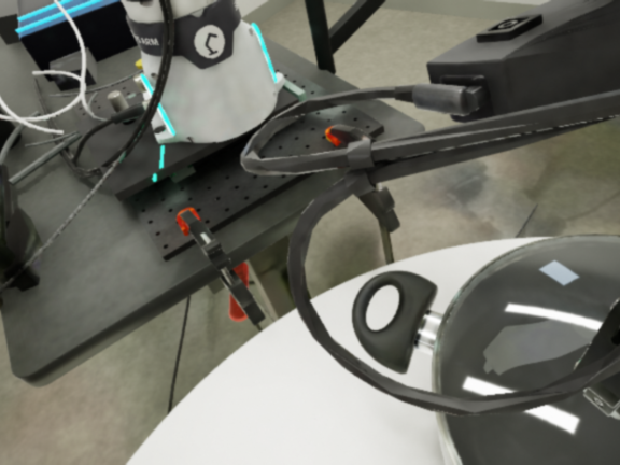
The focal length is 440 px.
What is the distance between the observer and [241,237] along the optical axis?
0.487 m

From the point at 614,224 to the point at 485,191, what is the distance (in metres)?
0.411

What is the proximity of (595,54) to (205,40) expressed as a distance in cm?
42.1

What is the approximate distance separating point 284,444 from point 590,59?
37.9 centimetres

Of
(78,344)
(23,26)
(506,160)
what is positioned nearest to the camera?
(78,344)

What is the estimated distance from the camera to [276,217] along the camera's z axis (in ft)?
1.629

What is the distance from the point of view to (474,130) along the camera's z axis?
0.328ft

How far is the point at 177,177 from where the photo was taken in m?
0.560

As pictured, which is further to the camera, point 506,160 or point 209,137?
point 506,160

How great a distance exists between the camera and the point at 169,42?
456mm

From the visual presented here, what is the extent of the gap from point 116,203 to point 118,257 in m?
0.098

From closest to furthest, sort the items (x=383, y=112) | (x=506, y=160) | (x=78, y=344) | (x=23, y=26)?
(x=78, y=344) → (x=383, y=112) → (x=23, y=26) → (x=506, y=160)

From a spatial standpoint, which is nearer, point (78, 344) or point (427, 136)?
point (427, 136)

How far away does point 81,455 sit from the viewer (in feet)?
4.024

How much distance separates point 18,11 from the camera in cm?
92.9

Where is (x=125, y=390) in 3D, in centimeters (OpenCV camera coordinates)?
(-53.4, 45.8, 133.1)

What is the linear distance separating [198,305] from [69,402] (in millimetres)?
444

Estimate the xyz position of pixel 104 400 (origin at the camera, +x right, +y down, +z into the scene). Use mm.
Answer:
(-587, 485, 1321)

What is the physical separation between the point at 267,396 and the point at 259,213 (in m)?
0.195

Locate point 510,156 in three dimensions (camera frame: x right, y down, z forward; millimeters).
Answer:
(767, -290, 1651)

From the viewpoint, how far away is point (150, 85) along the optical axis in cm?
51.2

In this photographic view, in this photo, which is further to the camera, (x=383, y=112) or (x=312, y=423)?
(x=383, y=112)

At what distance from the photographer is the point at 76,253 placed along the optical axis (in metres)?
0.526
